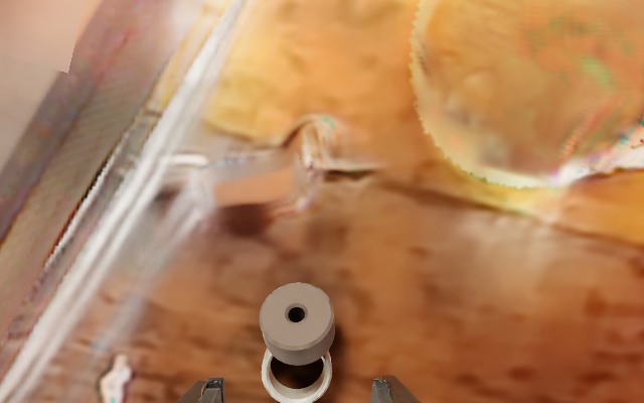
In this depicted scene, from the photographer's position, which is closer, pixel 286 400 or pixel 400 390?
pixel 400 390

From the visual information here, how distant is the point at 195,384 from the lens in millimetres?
89

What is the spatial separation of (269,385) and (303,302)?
0.077 ft

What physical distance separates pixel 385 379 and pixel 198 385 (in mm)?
35

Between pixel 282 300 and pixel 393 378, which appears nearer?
pixel 393 378

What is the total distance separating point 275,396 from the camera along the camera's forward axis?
0.118 m

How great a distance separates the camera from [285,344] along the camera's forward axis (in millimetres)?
106

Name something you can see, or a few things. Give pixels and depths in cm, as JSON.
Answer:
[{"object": "short sleeve", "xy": [311, 395], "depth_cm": 11.9}, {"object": "thick grey cylinder", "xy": [289, 311], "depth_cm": 11.3}]

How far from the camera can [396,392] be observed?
0.084 metres

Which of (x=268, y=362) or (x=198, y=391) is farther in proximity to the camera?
(x=268, y=362)

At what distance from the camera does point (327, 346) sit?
0.112 metres

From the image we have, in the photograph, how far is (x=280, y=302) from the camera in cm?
11.3

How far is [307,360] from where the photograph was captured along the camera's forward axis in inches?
4.35

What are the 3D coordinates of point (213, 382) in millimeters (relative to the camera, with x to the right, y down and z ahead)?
(-20, 33, 88)

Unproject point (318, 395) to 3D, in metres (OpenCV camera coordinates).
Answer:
(-0.001, 0.048, 0.118)

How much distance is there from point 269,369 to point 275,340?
17 mm

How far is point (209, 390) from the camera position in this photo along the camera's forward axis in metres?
0.086
